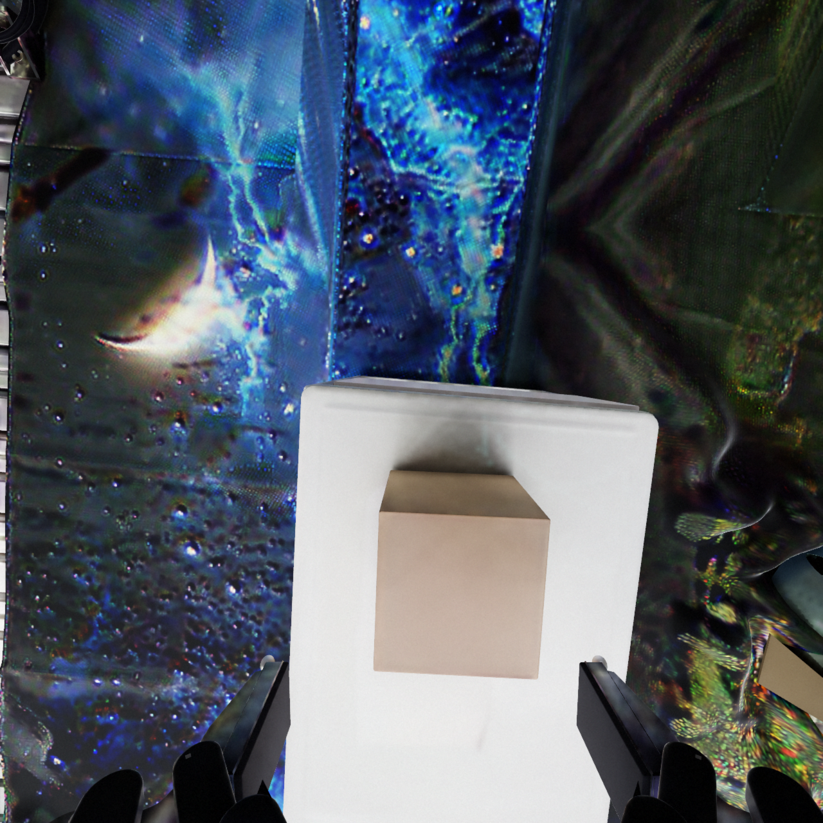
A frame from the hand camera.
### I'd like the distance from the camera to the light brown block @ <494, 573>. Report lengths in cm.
15.3 cm

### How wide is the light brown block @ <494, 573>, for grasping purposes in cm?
5.8 cm

